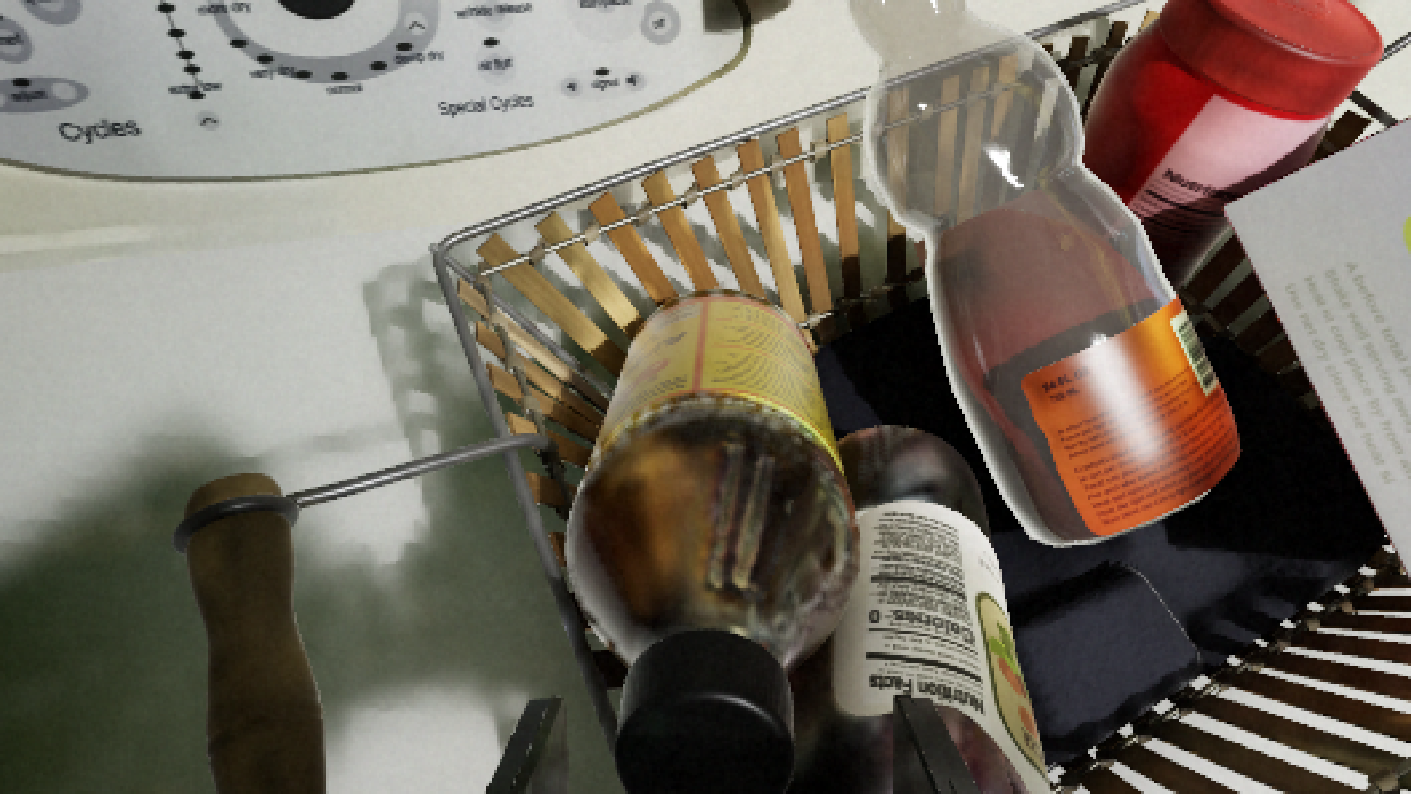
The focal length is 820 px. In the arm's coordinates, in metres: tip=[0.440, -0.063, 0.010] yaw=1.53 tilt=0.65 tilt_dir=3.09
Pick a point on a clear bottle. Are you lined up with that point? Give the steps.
Clear bottle: at (1003, 193)
Spot straight below the gripper: (728, 740)
Offset right in the image ≈ 0.088 m
Offset up in the image ≈ 0.158 m
Image right, in the arm's axes = (cos(yaw), sin(yaw)) = (cos(1.53), sin(1.53)) = (0.041, 0.999)
Image up, in the arm's axes = (-sin(yaw), cos(yaw)) = (-0.999, 0.041)
Move = offset right × image right + offset up × image up = 0.088 × (0.041, 0.999) + 0.158 × (-0.999, 0.041) = (-0.154, 0.094) m
Goal = tip + move = (0.440, -0.063) + (-0.154, 0.094) = (0.286, 0.031) m
Length of the move = √((-0.154)² + 0.094²) = 0.180 m
Lined up (within 0.02 m)? 0.180 ≥ 0.02, so no
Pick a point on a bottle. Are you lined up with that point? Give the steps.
Bottle: at (733, 415)
Spot straight below the gripper: (728, 740)
Offset right in the image ≈ 0.001 m
Offset up in the image ≈ 0.066 m
Image right, in the arm's axes = (cos(yaw), sin(yaw)) = (cos(1.53), sin(1.53)) = (0.041, 0.999)
Image up, in the arm's axes = (-sin(yaw), cos(yaw)) = (-0.999, 0.041)
Move = offset right × image right + offset up × image up = 0.001 × (0.041, 0.999) + 0.066 × (-0.999, 0.041) = (-0.066, 0.004) m
Goal = tip + move = (0.440, -0.063) + (-0.066, 0.004) = (0.374, -0.059) m
Length of the move = √((-0.066)² + 0.004²) = 0.066 m
Lined up (within 0.02 m)? 0.066 ≥ 0.02, so no
